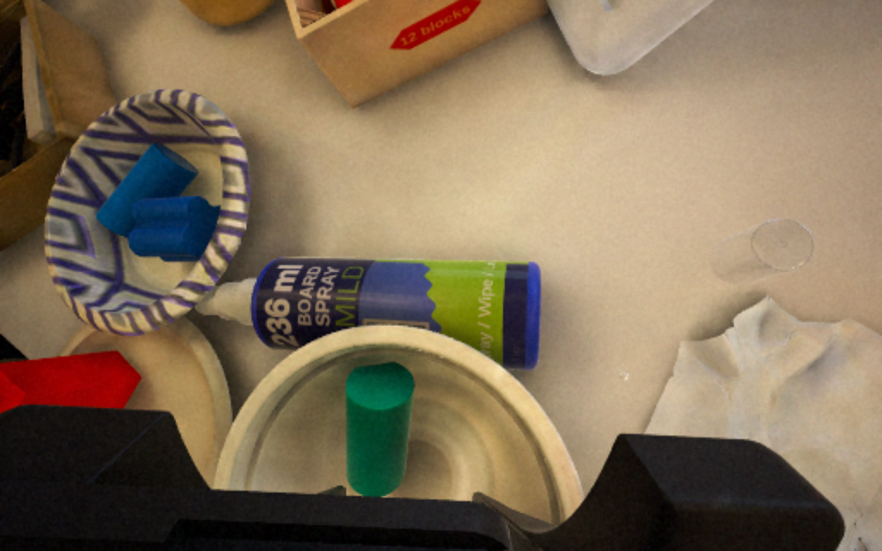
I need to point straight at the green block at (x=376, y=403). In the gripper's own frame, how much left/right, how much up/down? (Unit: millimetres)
left by 14 millimetres; up by 26 millimetres
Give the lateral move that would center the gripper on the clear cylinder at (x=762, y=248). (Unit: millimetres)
right by 139 millimetres
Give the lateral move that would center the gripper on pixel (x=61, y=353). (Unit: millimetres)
left by 238 millimetres
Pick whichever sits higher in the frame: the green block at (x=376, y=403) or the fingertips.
the green block at (x=376, y=403)
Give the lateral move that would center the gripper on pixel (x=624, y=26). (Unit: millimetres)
right by 102 millimetres
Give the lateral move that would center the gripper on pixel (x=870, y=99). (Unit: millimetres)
right by 217 millimetres
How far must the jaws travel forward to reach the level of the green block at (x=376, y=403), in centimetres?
about 2.2 centimetres
